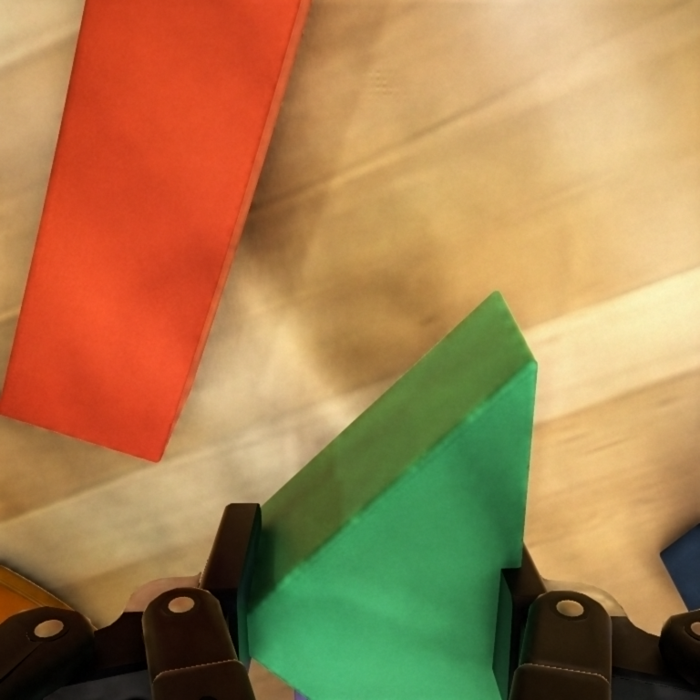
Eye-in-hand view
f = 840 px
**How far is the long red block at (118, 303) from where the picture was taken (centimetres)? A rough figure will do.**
approximately 17cm

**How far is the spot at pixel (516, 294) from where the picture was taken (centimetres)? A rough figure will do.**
approximately 21cm

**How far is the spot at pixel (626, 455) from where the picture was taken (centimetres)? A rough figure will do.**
approximately 23cm

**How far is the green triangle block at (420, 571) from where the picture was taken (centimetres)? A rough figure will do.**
approximately 14cm

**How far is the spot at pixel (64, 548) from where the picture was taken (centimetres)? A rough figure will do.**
approximately 24cm

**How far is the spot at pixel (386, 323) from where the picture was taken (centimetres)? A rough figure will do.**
approximately 21cm

